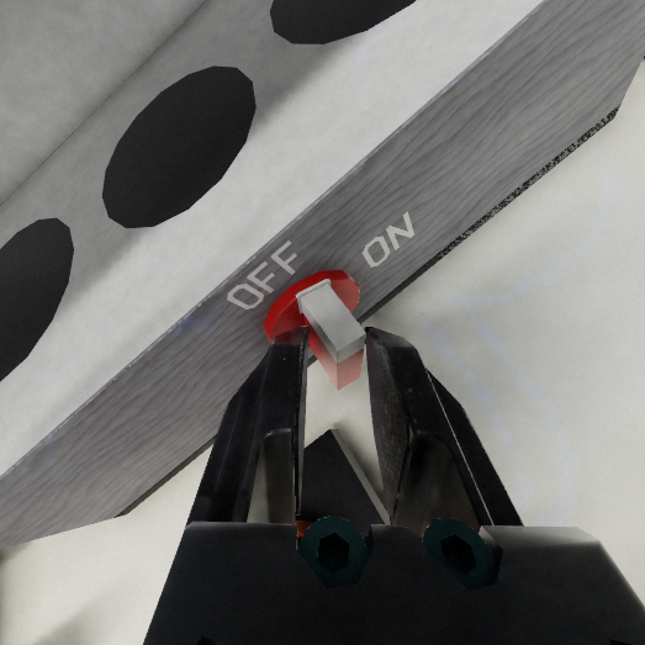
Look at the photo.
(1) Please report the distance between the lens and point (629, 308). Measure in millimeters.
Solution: That's 113 millimeters.
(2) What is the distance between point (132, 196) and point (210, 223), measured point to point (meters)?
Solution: About 0.044 meters apart.
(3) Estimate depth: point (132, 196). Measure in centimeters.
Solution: Looks like 11.2 centimeters.
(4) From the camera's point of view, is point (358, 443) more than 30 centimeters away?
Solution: no
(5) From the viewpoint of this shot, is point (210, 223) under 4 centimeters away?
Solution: no
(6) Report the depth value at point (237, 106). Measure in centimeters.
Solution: Its depth is about 10.3 centimeters.
